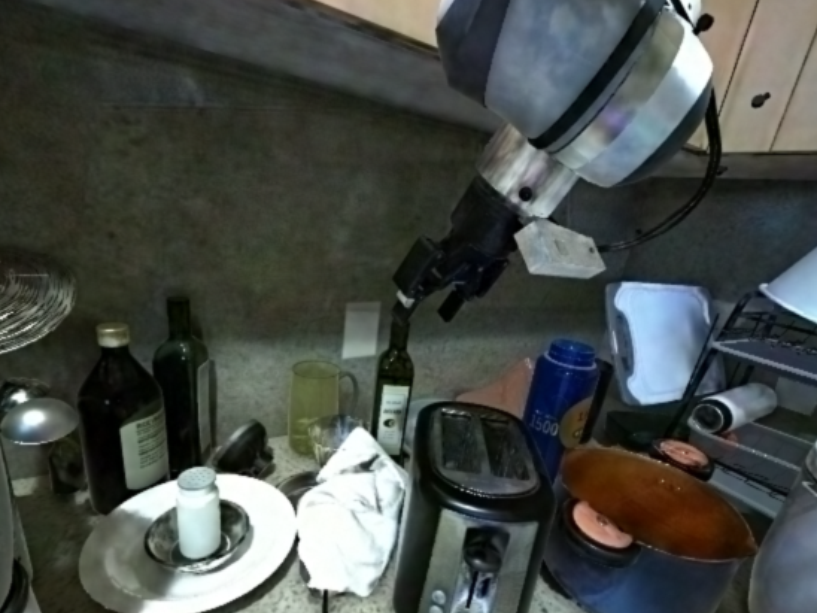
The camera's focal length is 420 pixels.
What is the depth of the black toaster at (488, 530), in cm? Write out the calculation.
Actual size ≈ 14.9 cm
Opposite edges: (401, 518), (547, 539)
Apparent size = √((547 - 401)² + (539 - 518)²) = 148 px
Distance from the camera = focal length × actual size / apparent size = 420 × 14.9 / 148 = 42.3 cm
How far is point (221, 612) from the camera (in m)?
0.463
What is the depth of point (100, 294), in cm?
57.9
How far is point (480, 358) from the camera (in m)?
1.007
